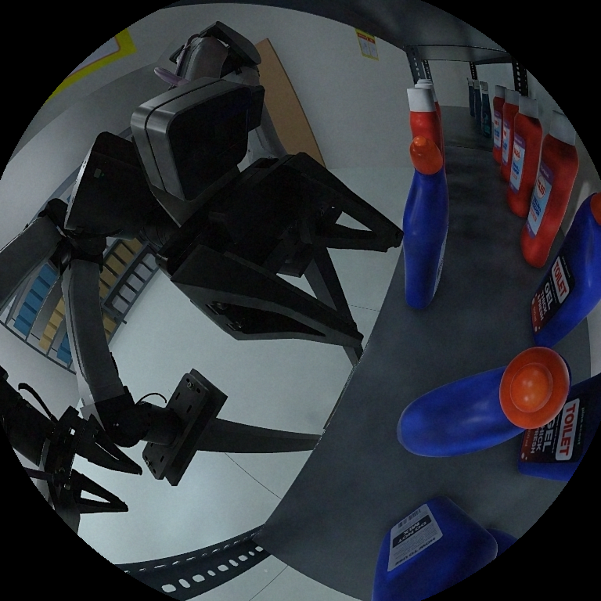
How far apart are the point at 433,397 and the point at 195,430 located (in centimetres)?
35.4

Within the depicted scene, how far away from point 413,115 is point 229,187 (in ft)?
0.985

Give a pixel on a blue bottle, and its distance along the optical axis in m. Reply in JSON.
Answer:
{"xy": [458, 432], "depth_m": 0.077}

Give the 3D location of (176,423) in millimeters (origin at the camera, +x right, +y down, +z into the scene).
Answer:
(-191, 190, 270)

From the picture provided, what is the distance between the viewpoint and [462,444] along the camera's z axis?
0.247 feet

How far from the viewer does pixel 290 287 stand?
0.284ft

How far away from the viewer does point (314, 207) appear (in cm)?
13.9

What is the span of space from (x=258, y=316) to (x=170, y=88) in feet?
0.893

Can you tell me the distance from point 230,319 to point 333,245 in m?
0.084

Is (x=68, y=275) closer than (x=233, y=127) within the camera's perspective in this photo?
No

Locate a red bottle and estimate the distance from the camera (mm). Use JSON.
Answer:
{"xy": [542, 232], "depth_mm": 180}

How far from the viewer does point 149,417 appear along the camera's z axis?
221mm

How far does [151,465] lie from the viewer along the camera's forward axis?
24.3 centimetres

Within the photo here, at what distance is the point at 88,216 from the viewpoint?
0.286ft

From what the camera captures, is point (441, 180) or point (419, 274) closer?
point (441, 180)

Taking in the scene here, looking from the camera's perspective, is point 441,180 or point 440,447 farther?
point 441,180

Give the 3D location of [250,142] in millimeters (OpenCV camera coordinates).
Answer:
(-81, -252, 289)

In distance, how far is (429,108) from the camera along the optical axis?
191 mm

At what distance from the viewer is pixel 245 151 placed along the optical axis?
0.281 ft
